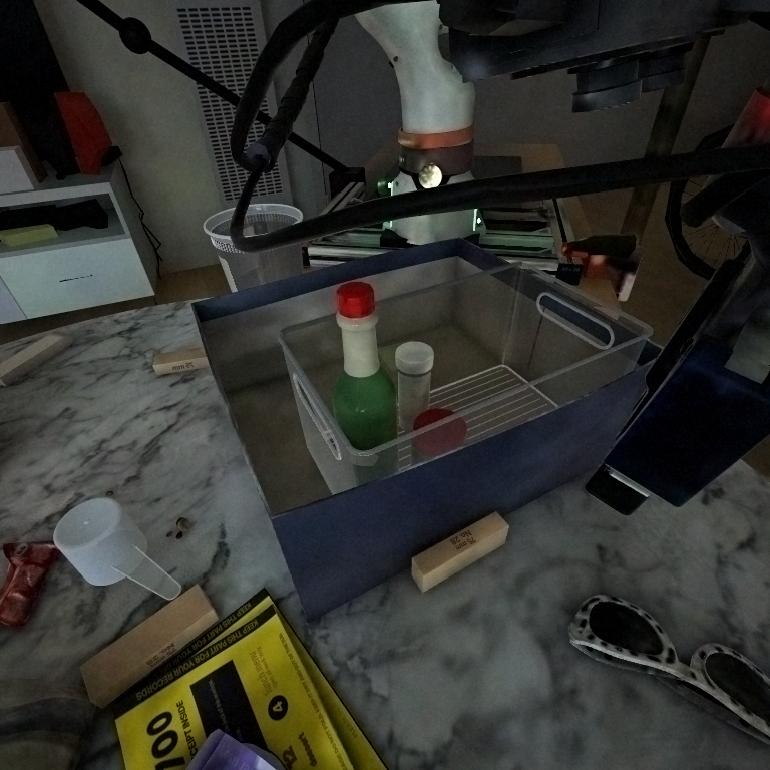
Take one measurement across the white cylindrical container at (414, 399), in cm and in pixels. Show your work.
True size ≈ 2.9 cm
Opposite edges: (398, 399), (430, 399)
Size in the image = 430 − 398 = 32 px
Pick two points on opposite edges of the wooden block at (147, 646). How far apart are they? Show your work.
True size ≈ 2.8 cm
Opposite edges: (134, 627), (160, 664)
Size in the image = √((160 − 134)² + (664 − 627)²) = 45 px
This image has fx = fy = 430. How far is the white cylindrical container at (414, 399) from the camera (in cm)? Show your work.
Depth = focal length × true size / size in the image = 430 × 2.9 / 32 = 39.0 cm
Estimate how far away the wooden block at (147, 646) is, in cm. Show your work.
Depth = focal length × true size / size in the image = 430 × 2.8 / 45 = 26.8 cm
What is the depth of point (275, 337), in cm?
46.4
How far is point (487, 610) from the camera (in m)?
0.295
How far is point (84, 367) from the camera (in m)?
0.530
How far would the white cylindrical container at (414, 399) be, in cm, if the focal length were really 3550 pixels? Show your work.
Depth = focal length × true size / size in the image = 3550 × 2.9 / 32 = 321.7 cm
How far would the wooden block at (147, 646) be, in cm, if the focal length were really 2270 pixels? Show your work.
Depth = focal length × true size / size in the image = 2270 × 2.8 / 45 = 141.2 cm
